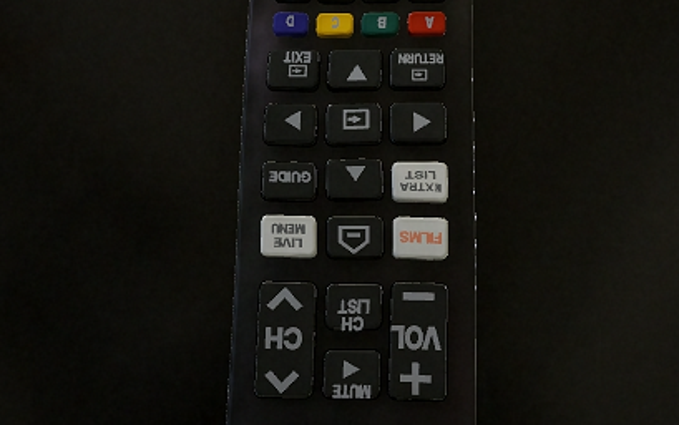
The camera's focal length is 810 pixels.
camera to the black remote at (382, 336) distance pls The distance between the lens and the black remote at (382, 336) is 14.3 cm.
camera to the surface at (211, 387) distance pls The distance between the lens and the surface at (211, 387) is 19.6 cm.
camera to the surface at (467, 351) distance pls The distance between the lens and the surface at (467, 351) is 14.3 cm.
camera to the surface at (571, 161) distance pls The distance between the lens and the surface at (571, 161) is 20.7 cm.
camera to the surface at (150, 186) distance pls The distance between the lens and the surface at (150, 186) is 20.5 cm.
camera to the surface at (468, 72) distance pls The distance between the lens and the surface at (468, 72) is 15.2 cm.
